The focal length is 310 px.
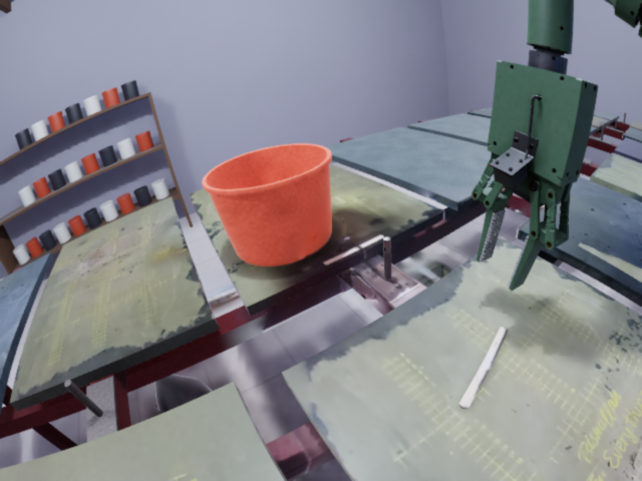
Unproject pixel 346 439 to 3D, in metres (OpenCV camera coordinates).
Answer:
(0.024, 0.188, 0.253)

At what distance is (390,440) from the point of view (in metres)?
0.24

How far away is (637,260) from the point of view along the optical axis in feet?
1.14

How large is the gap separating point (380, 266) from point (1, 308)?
3.169 feet

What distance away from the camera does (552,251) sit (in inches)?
17.27

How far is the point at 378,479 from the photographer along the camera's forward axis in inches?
8.38

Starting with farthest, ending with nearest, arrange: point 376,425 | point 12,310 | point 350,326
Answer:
1. point 350,326
2. point 12,310
3. point 376,425

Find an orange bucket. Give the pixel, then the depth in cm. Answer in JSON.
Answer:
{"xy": [278, 222], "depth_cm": 45.7}

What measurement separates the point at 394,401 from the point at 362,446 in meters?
0.06

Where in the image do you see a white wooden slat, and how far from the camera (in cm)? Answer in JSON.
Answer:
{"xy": [494, 349], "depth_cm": 30.2}

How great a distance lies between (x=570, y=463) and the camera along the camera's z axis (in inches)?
6.60

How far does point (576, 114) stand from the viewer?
172 mm

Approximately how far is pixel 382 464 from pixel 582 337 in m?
0.29

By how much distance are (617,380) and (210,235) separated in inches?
28.97

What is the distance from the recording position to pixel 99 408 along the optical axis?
300 mm

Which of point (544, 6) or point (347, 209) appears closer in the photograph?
point (544, 6)

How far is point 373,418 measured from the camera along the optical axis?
268 millimetres

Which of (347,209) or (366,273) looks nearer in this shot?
(366,273)

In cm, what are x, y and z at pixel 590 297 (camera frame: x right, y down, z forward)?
(38.5, 8.1, 32.4)
